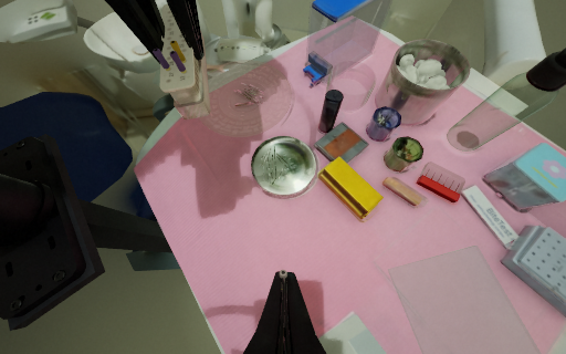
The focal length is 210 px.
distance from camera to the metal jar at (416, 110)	230mm.
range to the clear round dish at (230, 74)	292mm.
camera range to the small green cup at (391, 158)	221mm.
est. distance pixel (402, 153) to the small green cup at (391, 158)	13mm.
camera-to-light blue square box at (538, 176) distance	189mm.
